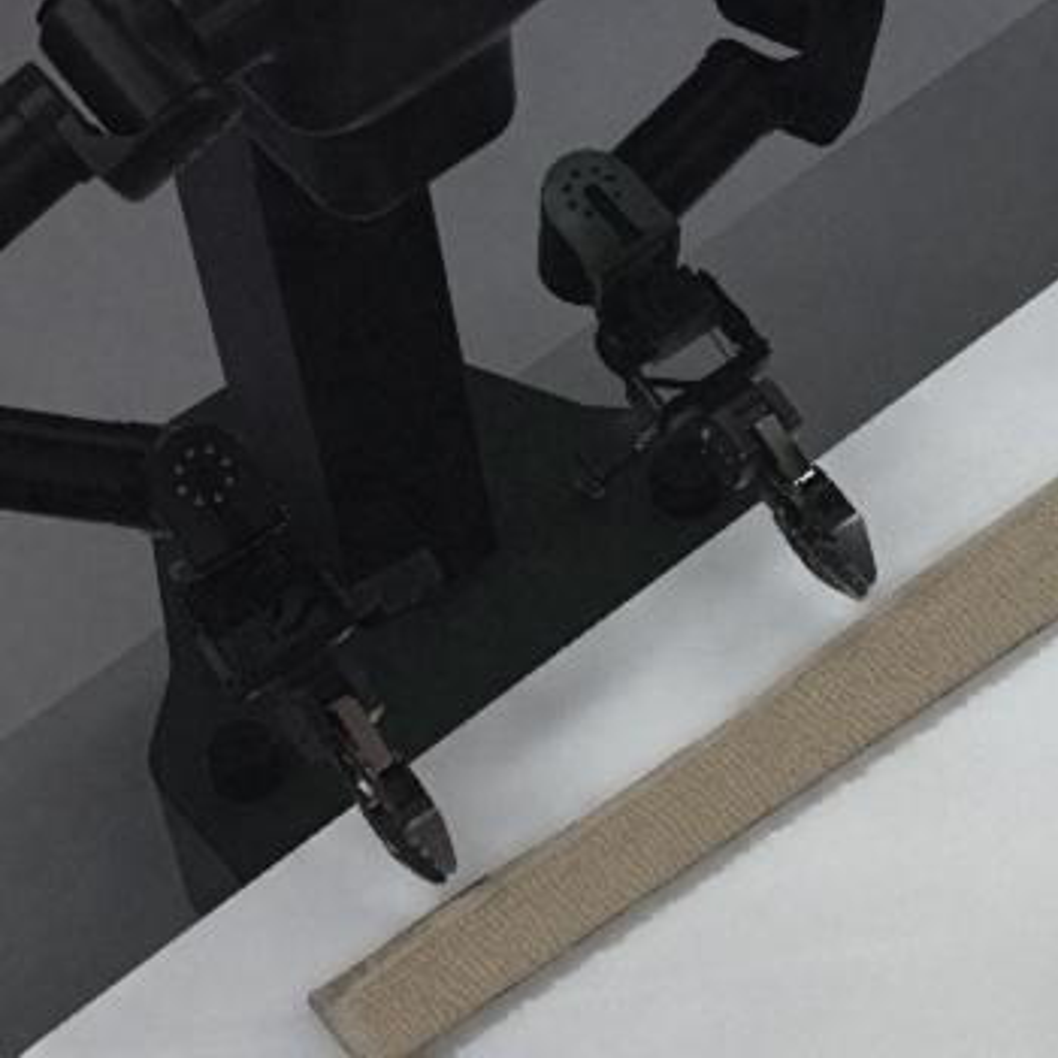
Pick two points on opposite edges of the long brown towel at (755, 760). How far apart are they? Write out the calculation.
Actual span ≈ 7.6 cm
Edge pixels: (727, 719), (784, 803)
Apparent span = √((784 − 727)² + (803 − 719)²) = 102 px
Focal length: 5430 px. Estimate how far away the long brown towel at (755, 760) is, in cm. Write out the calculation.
Depth = focal length × actual span ÷ apparent span = 5430 × 7.6 ÷ 102 = 404.6 cm
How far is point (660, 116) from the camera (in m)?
4.17
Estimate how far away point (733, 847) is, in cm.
401.1
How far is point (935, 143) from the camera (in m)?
5.48
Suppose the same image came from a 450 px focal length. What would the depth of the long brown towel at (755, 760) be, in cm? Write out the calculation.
Depth = focal length × actual span ÷ apparent span = 450 × 7.6 ÷ 102 = 33.5 cm
